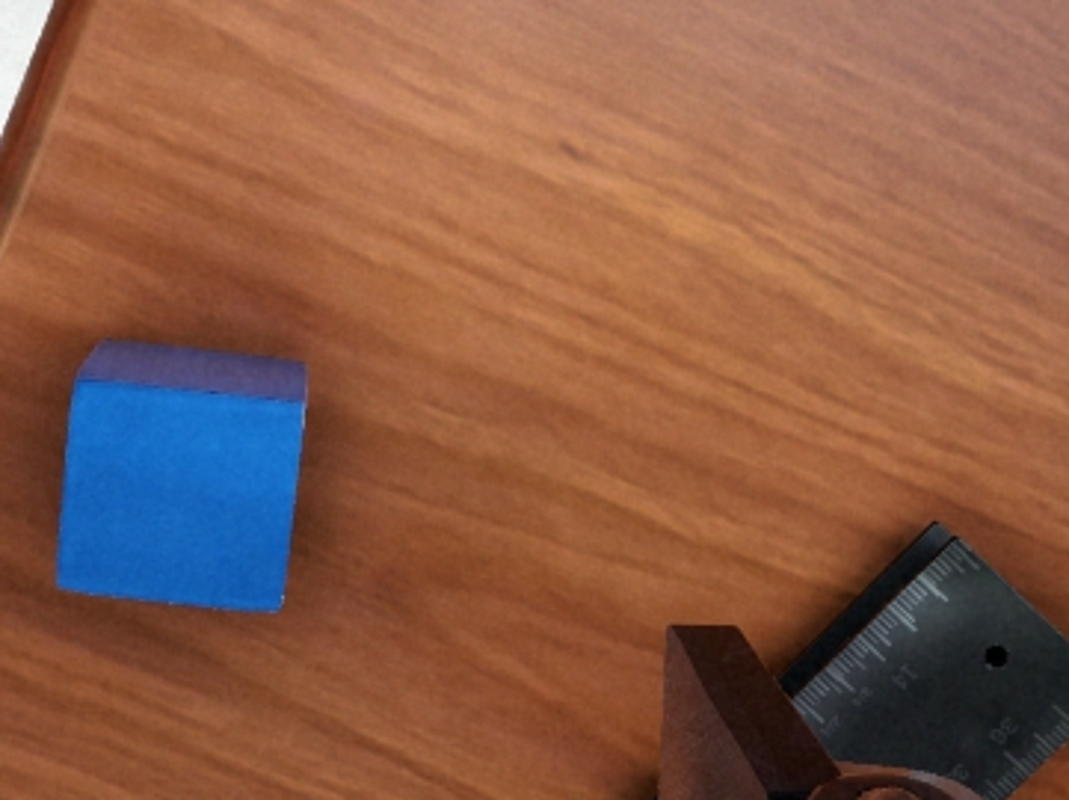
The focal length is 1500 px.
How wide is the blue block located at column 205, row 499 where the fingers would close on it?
Roughly 30 millimetres
